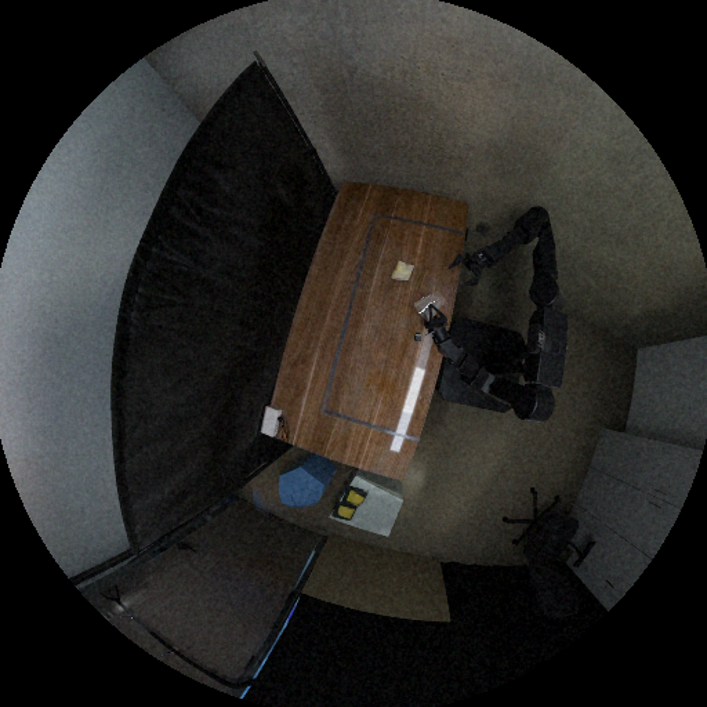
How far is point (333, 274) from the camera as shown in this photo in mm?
1189

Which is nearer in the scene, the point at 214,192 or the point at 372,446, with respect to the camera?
the point at 214,192

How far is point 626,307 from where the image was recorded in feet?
3.662

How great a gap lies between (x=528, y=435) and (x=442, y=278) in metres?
1.639

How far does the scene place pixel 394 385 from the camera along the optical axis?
109.6cm

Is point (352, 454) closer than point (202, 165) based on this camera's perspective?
No

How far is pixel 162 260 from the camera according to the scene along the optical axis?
42.1cm

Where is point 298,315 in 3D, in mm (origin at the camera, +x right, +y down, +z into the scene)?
(-268, -186, 1200)

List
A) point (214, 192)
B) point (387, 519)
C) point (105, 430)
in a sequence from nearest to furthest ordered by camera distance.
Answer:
point (214, 192) < point (105, 430) < point (387, 519)

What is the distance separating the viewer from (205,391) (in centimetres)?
64.9

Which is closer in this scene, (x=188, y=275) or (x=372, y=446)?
(x=188, y=275)

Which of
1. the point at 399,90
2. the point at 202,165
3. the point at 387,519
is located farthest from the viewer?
the point at 387,519

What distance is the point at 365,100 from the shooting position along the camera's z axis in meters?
0.638

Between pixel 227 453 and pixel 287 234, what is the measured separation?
2.998 feet

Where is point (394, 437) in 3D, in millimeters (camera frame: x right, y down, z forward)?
(184, 376, 1075)

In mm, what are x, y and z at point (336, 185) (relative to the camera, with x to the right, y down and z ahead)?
(-106, -1030, 1297)

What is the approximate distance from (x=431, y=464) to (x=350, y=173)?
2143mm

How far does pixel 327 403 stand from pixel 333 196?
117.2cm

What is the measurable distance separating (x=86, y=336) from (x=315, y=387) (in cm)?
115.7

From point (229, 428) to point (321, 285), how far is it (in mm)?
779

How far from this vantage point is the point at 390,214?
117.0 centimetres

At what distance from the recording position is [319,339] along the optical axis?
1.171m

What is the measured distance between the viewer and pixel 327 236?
3.985 feet
